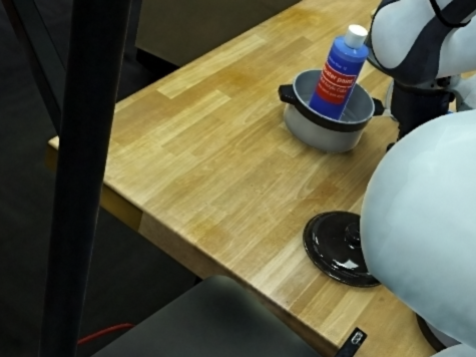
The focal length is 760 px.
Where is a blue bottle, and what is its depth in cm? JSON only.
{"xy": [324, 97], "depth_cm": 106.9}
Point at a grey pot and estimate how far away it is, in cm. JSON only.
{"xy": [325, 136], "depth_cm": 105.9}
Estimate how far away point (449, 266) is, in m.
0.340
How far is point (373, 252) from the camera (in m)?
0.365
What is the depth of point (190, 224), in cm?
90.0
